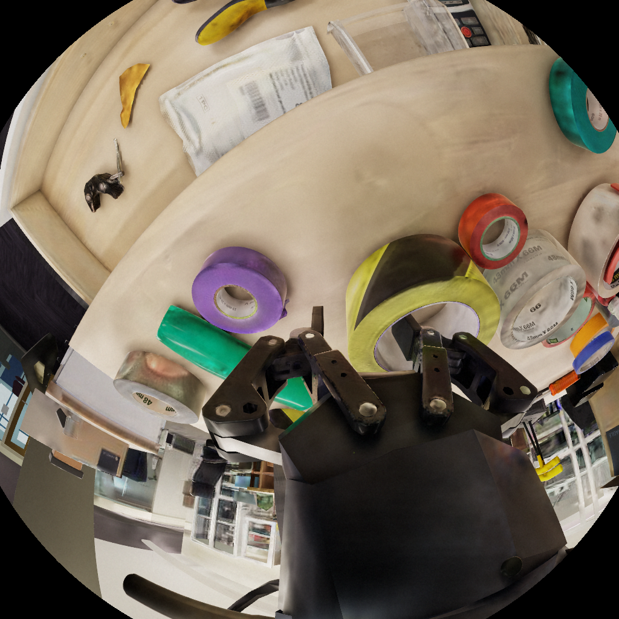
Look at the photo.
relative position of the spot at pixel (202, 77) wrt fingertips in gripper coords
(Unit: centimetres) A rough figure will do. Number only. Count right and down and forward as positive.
[-15, -24, +10]

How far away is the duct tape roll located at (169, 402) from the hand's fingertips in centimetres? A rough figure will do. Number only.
27

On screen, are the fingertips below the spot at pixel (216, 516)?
no

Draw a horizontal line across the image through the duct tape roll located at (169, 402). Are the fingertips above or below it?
above

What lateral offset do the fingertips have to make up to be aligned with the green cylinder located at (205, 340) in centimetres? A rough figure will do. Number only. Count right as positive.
-13

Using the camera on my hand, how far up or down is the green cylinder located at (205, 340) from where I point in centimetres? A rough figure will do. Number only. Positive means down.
+4

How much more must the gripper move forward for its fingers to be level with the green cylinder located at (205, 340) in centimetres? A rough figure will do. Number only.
2

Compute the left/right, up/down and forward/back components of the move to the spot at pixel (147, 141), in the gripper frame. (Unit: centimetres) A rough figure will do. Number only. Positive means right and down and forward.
[-25, -18, +13]

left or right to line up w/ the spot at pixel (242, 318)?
left

